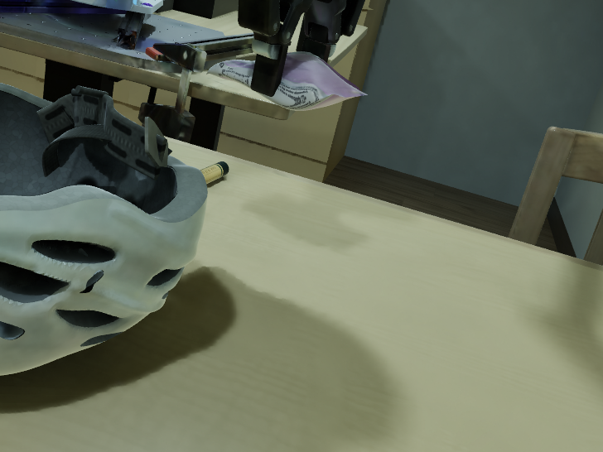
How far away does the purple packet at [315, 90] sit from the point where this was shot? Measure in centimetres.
50.3
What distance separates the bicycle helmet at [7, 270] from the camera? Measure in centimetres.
31.6
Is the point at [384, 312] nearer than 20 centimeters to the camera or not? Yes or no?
No
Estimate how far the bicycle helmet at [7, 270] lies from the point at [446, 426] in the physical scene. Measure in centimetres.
28.1
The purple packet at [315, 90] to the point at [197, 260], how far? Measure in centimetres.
17.2
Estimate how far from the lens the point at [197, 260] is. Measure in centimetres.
57.7
